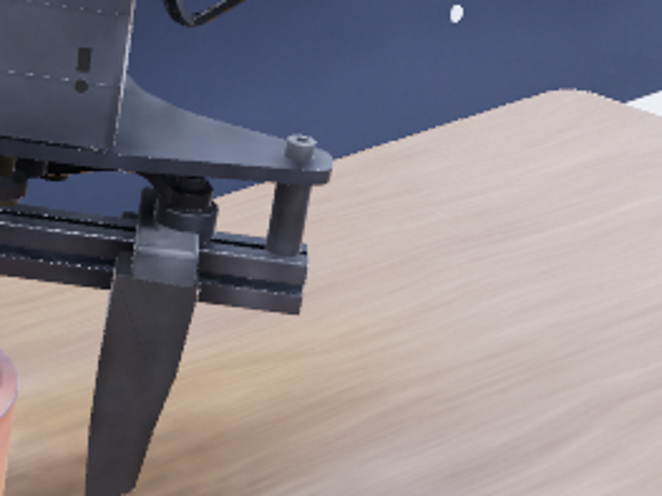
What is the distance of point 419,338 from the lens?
0.482m

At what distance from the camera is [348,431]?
1.436ft

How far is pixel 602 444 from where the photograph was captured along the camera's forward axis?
1.433 feet

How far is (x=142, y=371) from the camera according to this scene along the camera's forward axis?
0.345 meters

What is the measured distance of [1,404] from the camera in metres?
0.351

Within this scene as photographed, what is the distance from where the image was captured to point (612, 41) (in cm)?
97.1

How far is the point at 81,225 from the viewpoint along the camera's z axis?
0.348 m

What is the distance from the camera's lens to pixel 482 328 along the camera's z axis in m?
0.488

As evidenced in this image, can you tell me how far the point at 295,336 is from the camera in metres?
0.481
